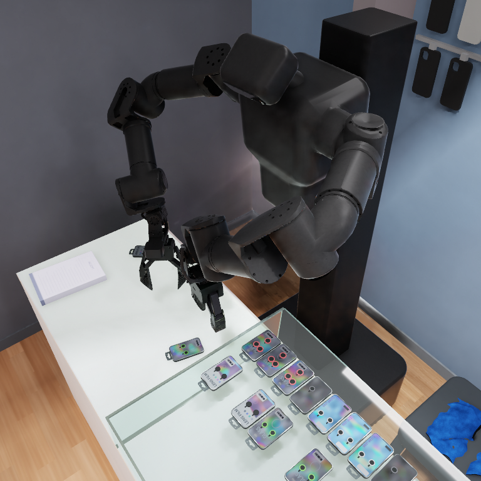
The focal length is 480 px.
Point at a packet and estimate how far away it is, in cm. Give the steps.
Location: (257, 349)
Opposite edges: (241, 358), (275, 335)
Apparent span = sqrt((275 - 241)**2 + (358 - 335)**2) = 41 px
True span ~ 10.7 cm
Distance from the camera = focal length * true span / apparent span = 480 * 10.7 / 41 = 125.3 cm
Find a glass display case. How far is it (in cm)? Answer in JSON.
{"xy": [163, 416], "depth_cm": 106.3}
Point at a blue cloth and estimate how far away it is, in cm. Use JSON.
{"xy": [457, 416], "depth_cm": 155.0}
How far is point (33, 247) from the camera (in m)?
2.152
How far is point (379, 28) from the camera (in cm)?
107.7
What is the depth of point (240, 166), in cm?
278.2
